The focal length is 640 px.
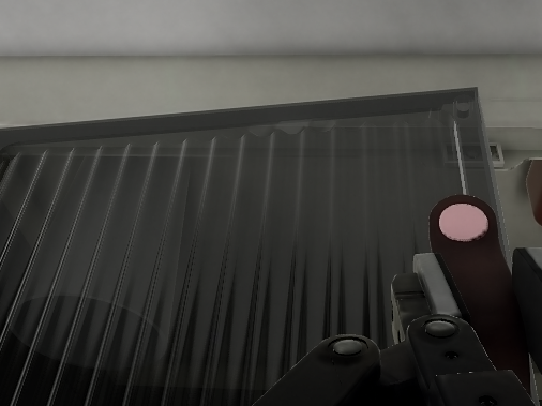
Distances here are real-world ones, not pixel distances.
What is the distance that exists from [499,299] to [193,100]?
15.7 centimetres

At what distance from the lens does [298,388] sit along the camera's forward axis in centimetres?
10.5

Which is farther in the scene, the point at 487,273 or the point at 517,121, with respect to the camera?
the point at 517,121

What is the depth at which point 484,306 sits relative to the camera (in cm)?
15.9

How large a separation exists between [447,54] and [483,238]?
11.8 centimetres

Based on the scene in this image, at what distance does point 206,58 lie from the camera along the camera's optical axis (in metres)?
0.286

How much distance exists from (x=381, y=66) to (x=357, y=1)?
1.18 inches

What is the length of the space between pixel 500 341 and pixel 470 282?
0.061ft

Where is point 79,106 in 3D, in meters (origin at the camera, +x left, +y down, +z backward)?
(0.080, -0.041, -0.271)

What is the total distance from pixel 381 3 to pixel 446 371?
0.623 feet

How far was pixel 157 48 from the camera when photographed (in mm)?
287

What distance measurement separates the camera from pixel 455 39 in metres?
0.269

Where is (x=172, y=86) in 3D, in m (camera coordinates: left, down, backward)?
(0.042, -0.050, -0.275)

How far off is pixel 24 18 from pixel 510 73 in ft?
0.690

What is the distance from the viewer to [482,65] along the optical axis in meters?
0.268

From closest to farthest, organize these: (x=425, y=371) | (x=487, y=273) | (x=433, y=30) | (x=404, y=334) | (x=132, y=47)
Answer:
(x=425, y=371)
(x=404, y=334)
(x=487, y=273)
(x=433, y=30)
(x=132, y=47)

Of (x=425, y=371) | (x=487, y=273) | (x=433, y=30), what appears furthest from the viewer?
(x=433, y=30)

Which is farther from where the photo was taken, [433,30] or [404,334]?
[433,30]

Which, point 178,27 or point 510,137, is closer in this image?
point 510,137

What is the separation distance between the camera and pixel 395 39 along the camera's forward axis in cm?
27.2

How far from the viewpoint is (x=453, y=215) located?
191 millimetres

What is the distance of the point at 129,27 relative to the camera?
280 millimetres

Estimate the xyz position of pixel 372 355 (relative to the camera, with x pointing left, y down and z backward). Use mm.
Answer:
(-18, 27, -112)
